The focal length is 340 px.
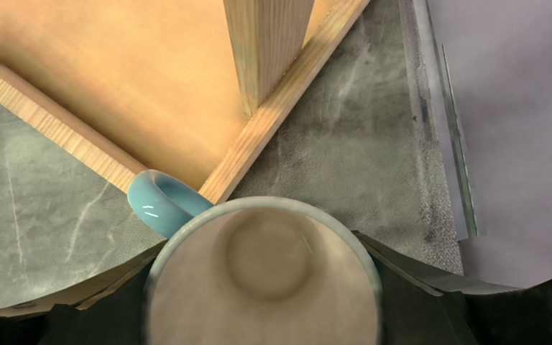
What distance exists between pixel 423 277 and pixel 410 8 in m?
0.26

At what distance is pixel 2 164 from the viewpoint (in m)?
0.26

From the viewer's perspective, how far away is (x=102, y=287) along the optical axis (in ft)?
0.29

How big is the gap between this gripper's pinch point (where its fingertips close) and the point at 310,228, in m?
0.06

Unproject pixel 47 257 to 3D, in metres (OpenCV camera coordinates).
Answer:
(-0.173, 0.064, 0.258)

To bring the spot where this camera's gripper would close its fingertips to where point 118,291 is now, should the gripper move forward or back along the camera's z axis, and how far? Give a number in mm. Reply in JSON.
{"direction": "back", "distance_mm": 56}

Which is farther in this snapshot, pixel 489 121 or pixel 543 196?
pixel 489 121

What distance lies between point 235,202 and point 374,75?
210mm

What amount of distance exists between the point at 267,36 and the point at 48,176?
0.22m

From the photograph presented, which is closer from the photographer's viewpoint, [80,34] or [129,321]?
[129,321]

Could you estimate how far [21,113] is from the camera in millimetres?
211

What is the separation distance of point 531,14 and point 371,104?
0.358ft

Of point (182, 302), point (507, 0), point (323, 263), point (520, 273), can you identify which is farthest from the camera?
point (520, 273)

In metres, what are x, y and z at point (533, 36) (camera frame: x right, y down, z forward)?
(0.151, -0.080, 0.200)

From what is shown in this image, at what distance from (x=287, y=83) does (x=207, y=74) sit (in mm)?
79

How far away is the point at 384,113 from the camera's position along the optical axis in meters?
0.27

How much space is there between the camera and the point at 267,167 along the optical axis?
266mm

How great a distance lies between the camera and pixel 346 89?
271 mm

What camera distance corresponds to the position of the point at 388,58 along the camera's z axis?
0.897ft

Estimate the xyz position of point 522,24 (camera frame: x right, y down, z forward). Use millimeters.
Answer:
(148, -89, 206)

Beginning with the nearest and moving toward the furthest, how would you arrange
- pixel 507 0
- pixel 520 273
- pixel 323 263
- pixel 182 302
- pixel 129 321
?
pixel 129 321, pixel 182 302, pixel 323 263, pixel 507 0, pixel 520 273

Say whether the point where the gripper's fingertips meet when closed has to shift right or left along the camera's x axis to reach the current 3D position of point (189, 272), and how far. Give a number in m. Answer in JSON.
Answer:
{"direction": "left", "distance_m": 0.032}

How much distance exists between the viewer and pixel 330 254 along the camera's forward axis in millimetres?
179

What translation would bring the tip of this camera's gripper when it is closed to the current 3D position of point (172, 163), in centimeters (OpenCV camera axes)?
(-7.4, -3.1, 11.7)

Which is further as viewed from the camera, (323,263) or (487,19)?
(487,19)

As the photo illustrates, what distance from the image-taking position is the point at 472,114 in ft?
0.87

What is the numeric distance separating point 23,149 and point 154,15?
0.14 metres
